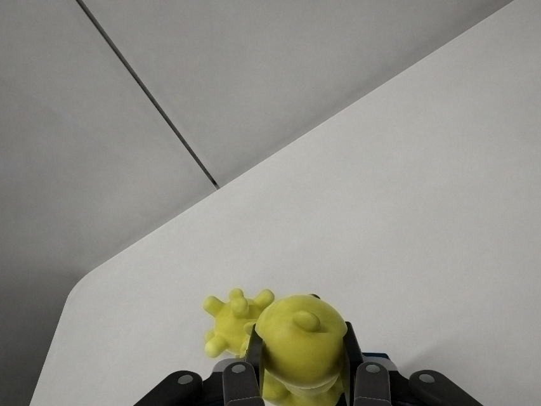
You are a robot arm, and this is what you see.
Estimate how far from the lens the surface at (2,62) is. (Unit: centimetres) 52.9 cm
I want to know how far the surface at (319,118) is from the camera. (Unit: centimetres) 67.8 cm
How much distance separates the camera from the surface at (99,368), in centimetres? 45.1 cm
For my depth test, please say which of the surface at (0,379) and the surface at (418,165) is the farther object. the surface at (0,379)
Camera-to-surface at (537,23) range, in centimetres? 55.8 cm
